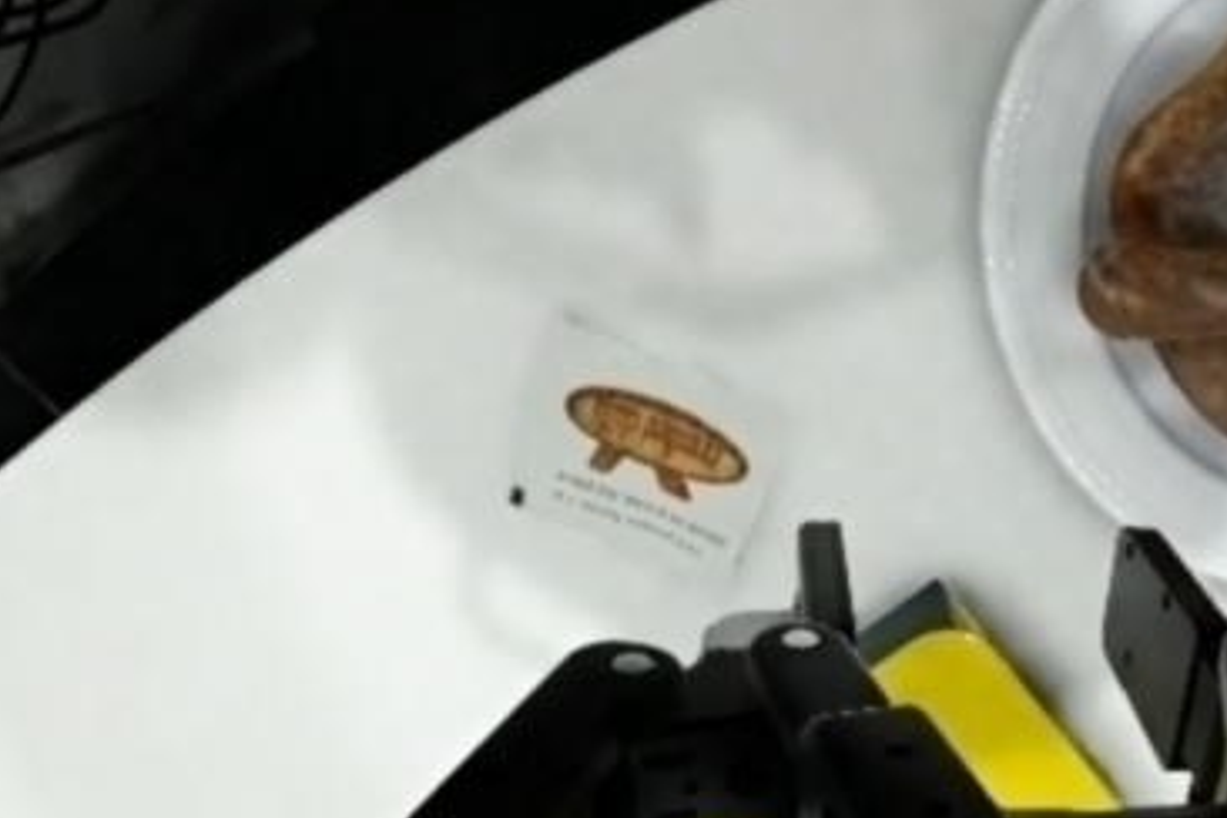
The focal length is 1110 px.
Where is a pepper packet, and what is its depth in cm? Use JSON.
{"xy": [705, 484], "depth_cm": 27.5}
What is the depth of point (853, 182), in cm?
24.7
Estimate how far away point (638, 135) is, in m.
0.243
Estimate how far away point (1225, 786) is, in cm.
11.0
